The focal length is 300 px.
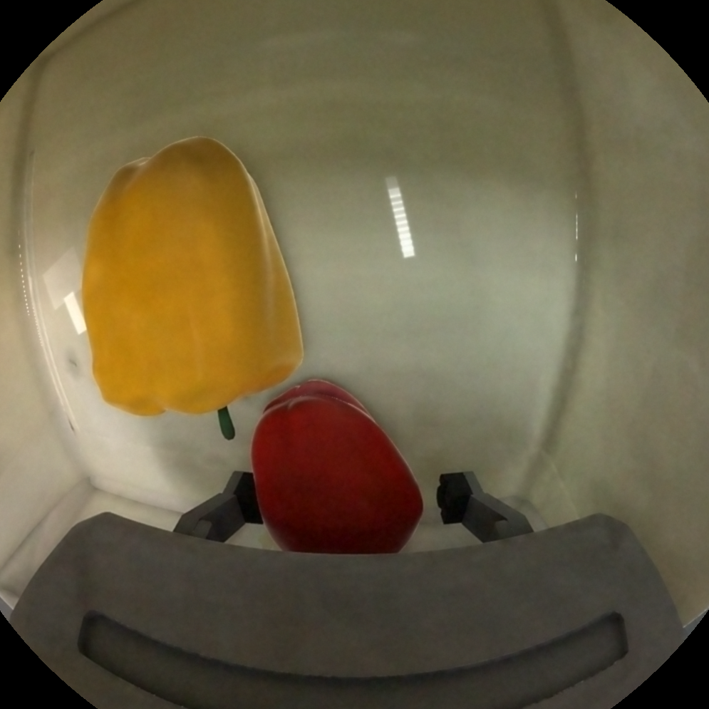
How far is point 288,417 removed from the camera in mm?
106

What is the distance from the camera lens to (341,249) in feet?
0.38

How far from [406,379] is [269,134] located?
123mm

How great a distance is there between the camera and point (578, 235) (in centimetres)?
10.8

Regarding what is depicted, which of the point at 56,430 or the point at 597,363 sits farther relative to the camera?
the point at 56,430

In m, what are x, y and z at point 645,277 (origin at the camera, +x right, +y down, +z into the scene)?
(0.116, -0.031, 0.077)

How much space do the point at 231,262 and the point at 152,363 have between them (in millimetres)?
32

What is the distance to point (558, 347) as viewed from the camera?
0.425 ft

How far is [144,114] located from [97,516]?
0.17 m

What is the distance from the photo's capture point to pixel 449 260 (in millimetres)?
116

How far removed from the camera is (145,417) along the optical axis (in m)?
0.14

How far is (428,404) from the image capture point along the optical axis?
0.459 ft

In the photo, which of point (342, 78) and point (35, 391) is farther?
point (35, 391)

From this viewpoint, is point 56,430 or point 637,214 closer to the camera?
point 637,214

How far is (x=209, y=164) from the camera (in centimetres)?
6.3

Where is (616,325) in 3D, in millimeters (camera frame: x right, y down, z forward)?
(116, -13, 98)

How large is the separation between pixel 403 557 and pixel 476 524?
49mm
